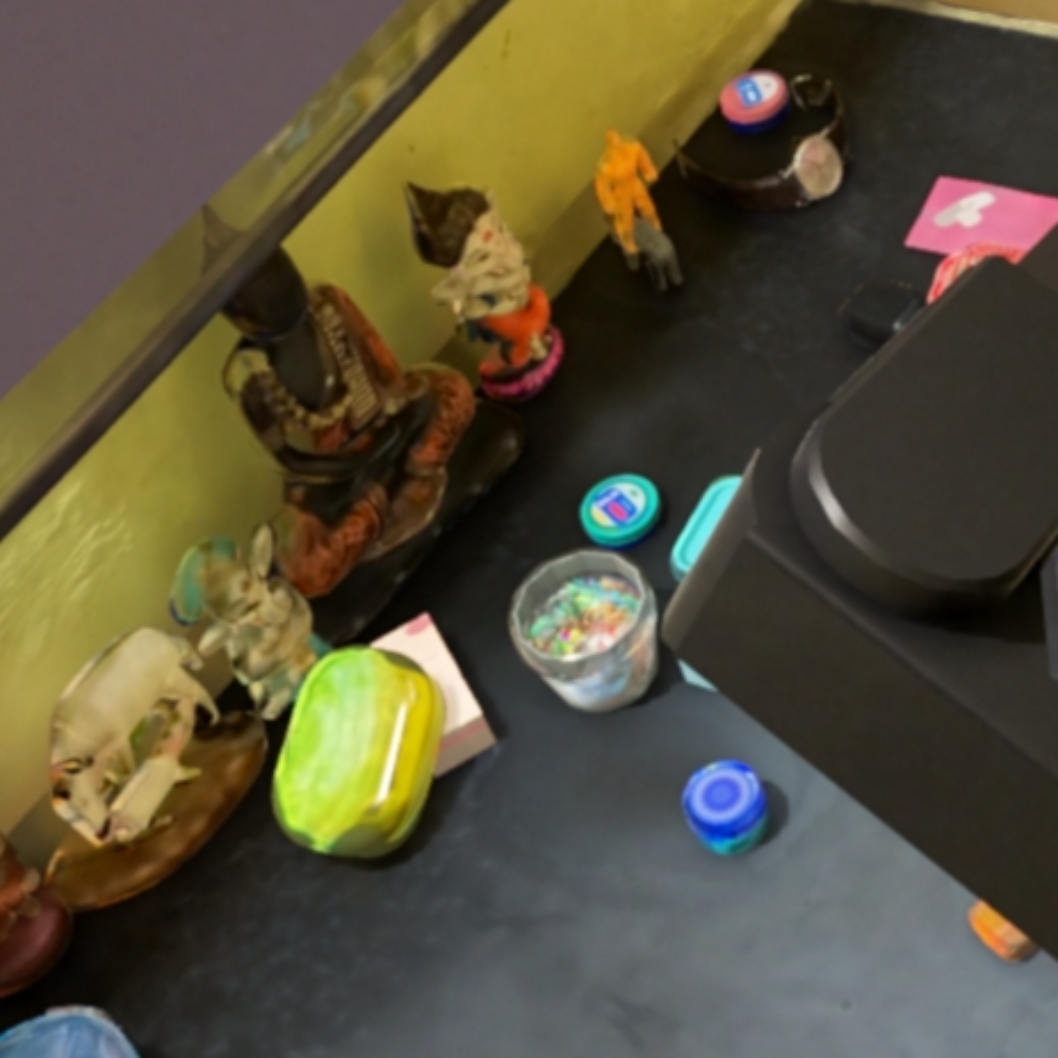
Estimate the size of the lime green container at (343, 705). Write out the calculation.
Physical span ≈ 10.4 cm
Edge pixels: (325, 852), (381, 647)
Span in the image = √((381 - 325)² + (852 - 647)²) = 213 px
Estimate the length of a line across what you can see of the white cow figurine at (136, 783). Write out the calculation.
Physical span ≈ 10.7 cm
Edge pixels: (54, 702), (200, 847)
Span in the image = √((200 - 54)² + (847 - 702)²) = 206 px
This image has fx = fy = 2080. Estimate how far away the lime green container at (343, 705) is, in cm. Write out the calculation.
Distance = focal length · physical span / span in the image = 2080 · 10.4 / 213 = 101.6 cm
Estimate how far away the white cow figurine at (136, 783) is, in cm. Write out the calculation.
Distance = focal length · physical span / span in the image = 2080 · 10.7 / 206 = 108.0 cm
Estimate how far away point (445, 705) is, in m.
1.067
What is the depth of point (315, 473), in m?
1.120
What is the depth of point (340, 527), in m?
1.133
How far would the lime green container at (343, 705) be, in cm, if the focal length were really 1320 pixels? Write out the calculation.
Distance = focal length · physical span / span in the image = 1320 · 10.4 / 213 = 64.5 cm
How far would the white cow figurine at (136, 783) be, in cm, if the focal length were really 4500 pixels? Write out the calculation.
Distance = focal length · physical span / span in the image = 4500 · 10.7 / 206 = 233.7 cm
